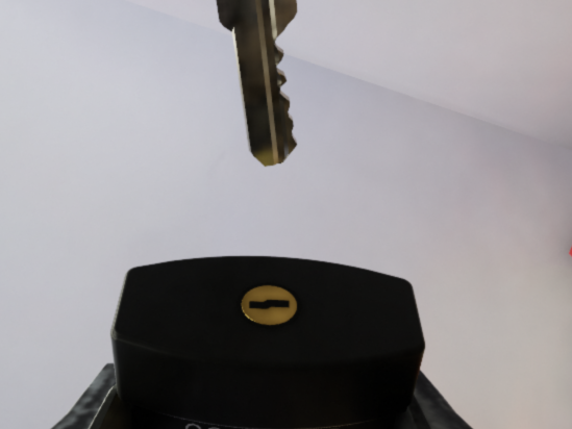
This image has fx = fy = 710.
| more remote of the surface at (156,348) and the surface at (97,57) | The surface at (97,57). |
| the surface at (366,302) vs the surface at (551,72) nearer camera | The surface at (366,302). |
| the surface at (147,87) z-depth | 80.9cm. |
